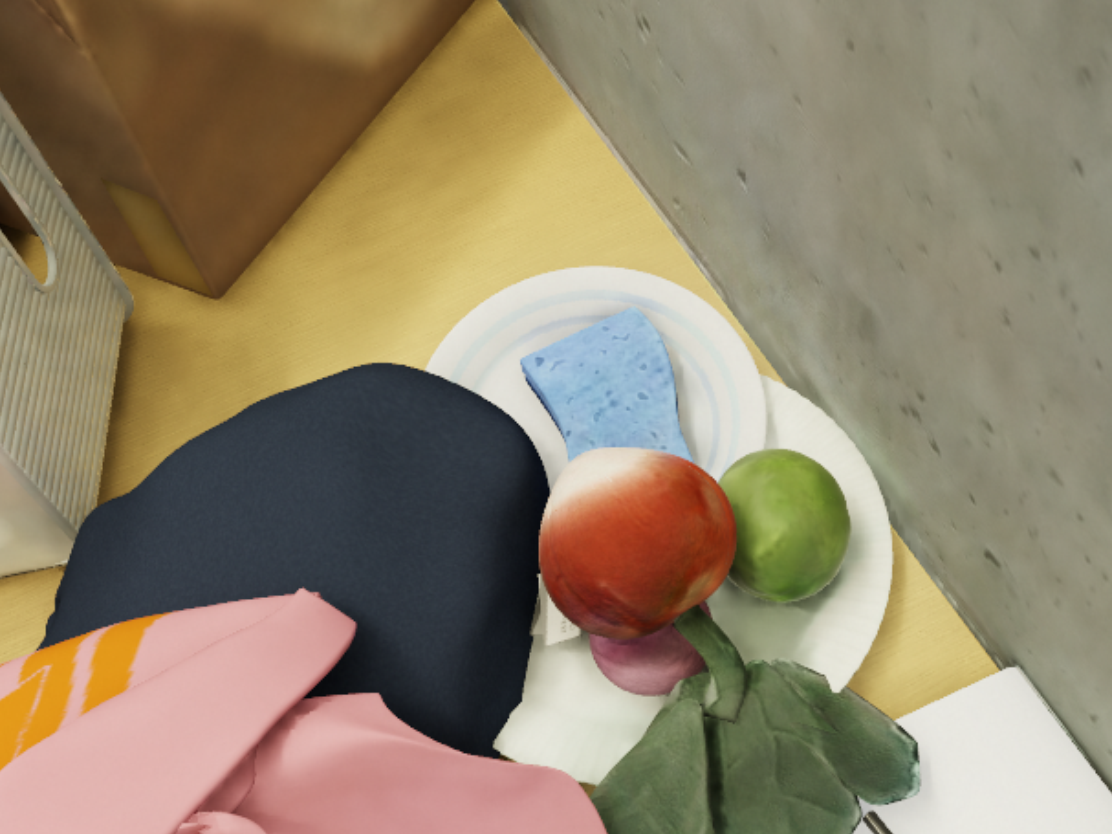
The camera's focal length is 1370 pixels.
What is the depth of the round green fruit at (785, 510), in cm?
59.5
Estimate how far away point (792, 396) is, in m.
0.67
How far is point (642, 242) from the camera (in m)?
0.77
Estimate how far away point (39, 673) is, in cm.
49.8
